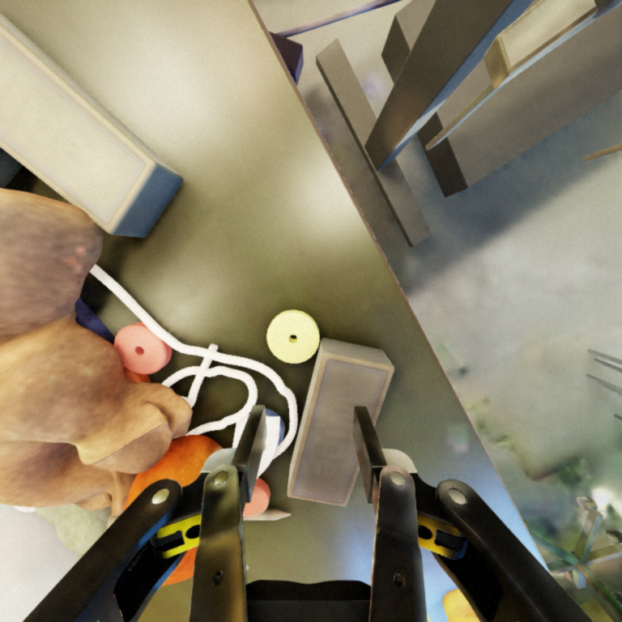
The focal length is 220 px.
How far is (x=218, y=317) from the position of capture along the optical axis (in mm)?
166

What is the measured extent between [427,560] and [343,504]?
155 mm

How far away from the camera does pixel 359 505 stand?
21.3 cm

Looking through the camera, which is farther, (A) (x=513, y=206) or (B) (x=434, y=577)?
(A) (x=513, y=206)

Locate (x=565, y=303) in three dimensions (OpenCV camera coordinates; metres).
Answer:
(1.035, -0.031, 0.903)

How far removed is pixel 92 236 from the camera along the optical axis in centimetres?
12.2

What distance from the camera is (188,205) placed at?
146 mm

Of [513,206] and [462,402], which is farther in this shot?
[462,402]

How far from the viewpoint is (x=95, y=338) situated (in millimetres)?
145

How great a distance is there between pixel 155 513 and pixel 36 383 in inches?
4.12

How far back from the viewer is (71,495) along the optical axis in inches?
5.89

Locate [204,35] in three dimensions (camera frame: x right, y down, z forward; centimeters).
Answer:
(-5.9, -15.3, 12.3)

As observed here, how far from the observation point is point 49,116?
0.110 m

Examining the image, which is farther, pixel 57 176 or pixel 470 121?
pixel 470 121

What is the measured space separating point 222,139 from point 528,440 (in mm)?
1629

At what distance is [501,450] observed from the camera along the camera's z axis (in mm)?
1095

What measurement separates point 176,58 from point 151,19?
2.0cm
